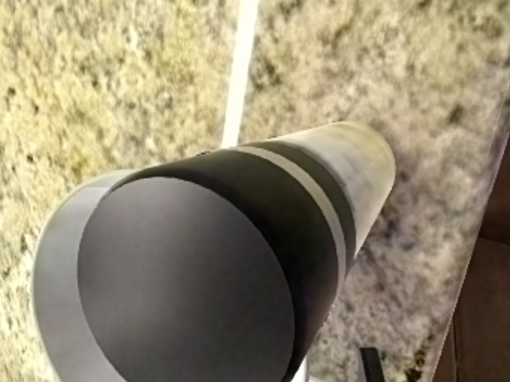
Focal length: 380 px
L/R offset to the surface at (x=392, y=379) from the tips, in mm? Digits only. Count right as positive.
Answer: 47
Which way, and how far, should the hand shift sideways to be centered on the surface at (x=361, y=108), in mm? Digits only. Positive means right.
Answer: 28
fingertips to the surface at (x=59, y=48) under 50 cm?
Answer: yes
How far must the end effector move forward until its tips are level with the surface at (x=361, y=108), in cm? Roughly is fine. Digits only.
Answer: 6
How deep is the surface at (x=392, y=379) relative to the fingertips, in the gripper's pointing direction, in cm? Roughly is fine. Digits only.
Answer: 5
